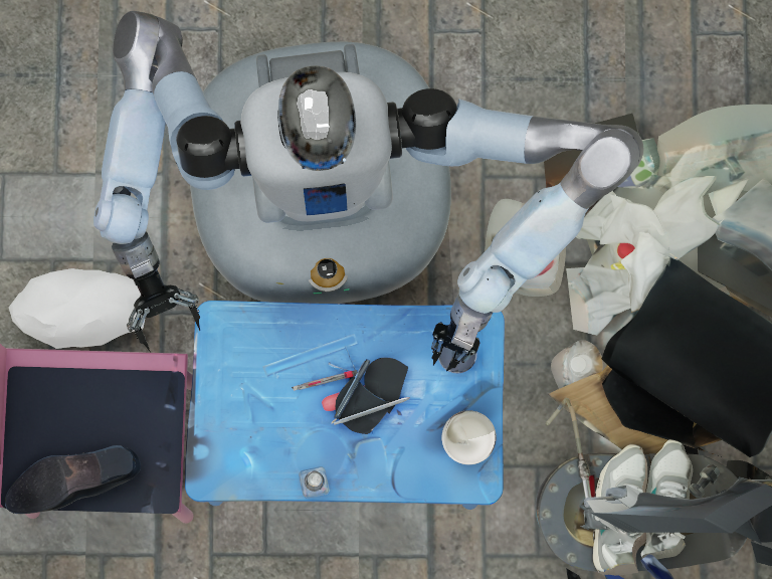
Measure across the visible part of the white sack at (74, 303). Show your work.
True span: about 17.4 cm
Opposite edges: (72, 268), (77, 346)
Span in pixels = sqrt((77 - 72)^2 + (346 - 268)^2) = 78 px
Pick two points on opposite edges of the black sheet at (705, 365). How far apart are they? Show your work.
True span: about 34.4 cm
Opposite edges: (657, 437), (746, 305)
Span in pixels = sqrt((746 - 657)^2 + (437 - 305)^2) = 159 px
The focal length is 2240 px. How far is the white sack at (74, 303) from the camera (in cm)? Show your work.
Distance = focal length * true span / span in pixels = 2240 * 17.4 / 78 = 499.7 cm
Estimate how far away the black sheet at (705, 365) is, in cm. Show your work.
Distance = focal length * true span / span in pixels = 2240 * 34.4 / 159 = 484.6 cm
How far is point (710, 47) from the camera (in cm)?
516.8
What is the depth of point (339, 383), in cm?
456.5
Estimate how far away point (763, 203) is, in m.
4.77
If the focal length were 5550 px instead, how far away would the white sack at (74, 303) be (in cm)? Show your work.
Distance = focal length * true span / span in pixels = 5550 * 17.4 / 78 = 1238.1 cm
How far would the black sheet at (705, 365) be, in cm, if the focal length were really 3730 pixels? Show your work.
Distance = focal length * true span / span in pixels = 3730 * 34.4 / 159 = 807.0 cm
